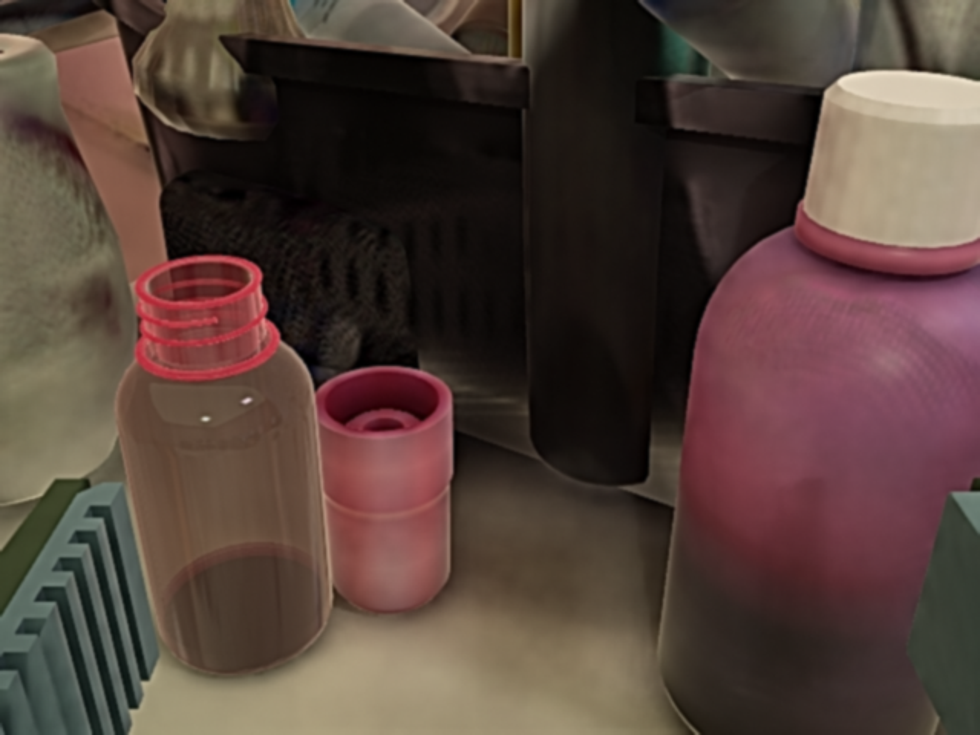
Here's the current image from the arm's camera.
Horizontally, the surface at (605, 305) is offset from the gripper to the right.
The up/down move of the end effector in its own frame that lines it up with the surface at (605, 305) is 3.7 cm down.
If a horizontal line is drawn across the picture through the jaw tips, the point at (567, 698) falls below it.
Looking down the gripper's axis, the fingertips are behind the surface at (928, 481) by 5.1 cm.
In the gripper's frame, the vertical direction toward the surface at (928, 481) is down.
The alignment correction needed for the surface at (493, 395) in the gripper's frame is 0.3 cm left and 8.2 cm down.
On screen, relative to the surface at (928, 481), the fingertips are lower.
